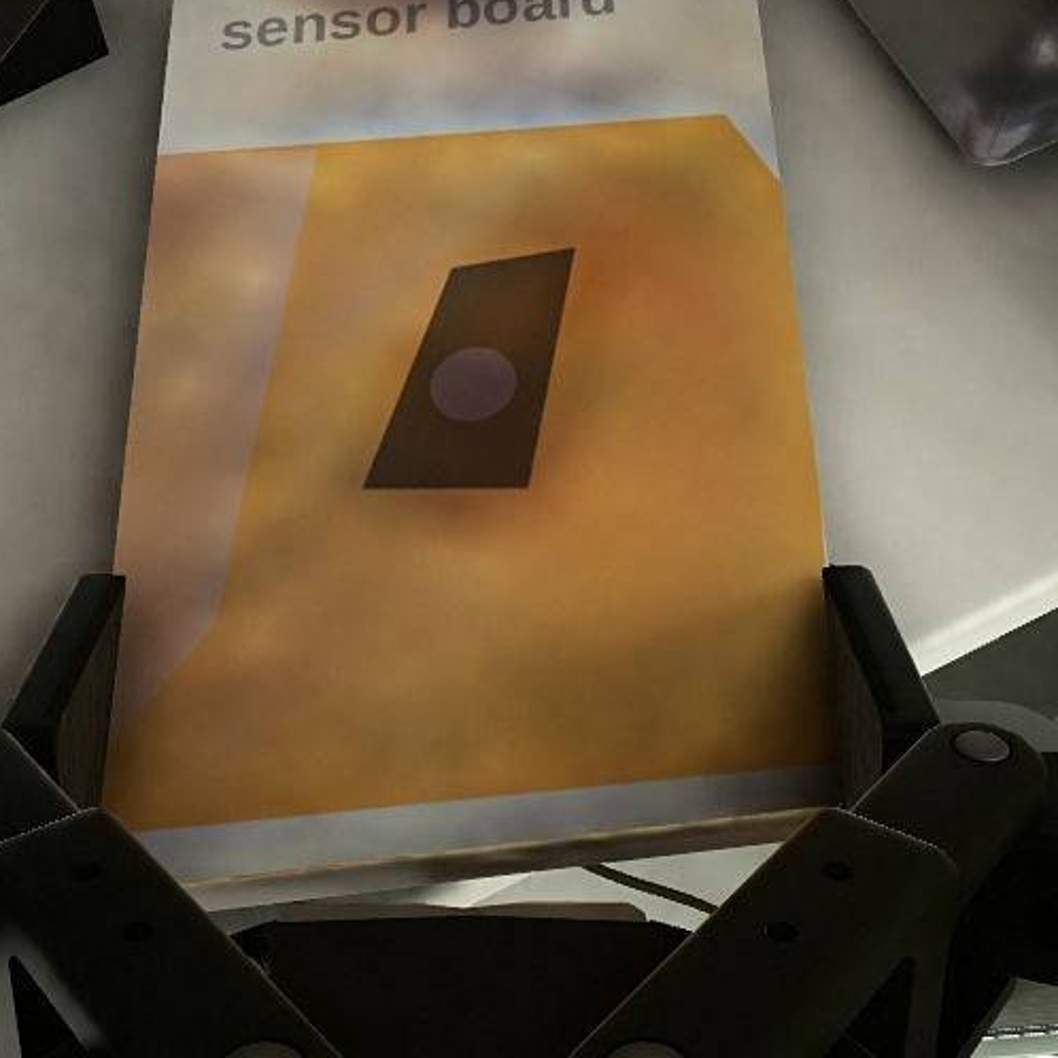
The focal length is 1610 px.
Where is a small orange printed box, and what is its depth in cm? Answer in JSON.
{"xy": [466, 436], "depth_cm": 19.5}
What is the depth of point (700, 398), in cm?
19.8
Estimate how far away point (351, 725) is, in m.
0.179
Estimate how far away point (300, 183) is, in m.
0.212
